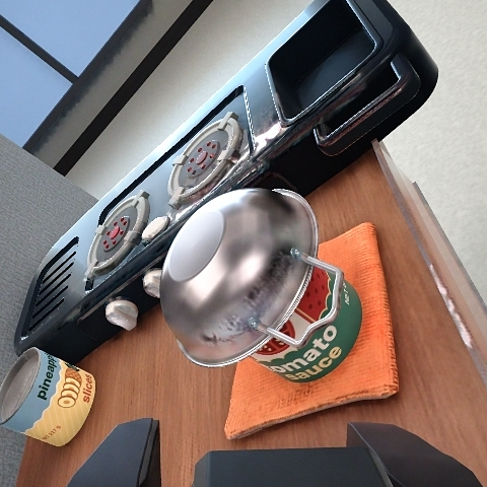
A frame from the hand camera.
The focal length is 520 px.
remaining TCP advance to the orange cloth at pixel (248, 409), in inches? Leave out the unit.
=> 5.4
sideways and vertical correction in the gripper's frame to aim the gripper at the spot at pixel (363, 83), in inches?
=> right: 3.1; up: 4.9
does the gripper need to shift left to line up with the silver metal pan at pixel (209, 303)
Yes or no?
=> yes
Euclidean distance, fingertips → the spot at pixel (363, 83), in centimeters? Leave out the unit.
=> 24.5
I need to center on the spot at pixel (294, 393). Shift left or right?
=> right
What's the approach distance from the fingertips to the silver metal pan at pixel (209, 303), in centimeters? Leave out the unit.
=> 8.1
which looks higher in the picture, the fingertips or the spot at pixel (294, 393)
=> the spot at pixel (294, 393)
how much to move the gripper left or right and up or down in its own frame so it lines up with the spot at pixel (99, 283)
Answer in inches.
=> left: 4.4; down: 1.1
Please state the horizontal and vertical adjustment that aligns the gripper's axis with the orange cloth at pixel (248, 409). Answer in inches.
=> right: 0.2; down: 2.4
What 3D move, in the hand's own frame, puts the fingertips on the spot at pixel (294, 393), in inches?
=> right: 1.2; down: 1.7; forward: 4.8
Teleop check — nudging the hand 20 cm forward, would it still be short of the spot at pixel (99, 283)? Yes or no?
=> yes
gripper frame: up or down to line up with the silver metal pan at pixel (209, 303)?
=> up
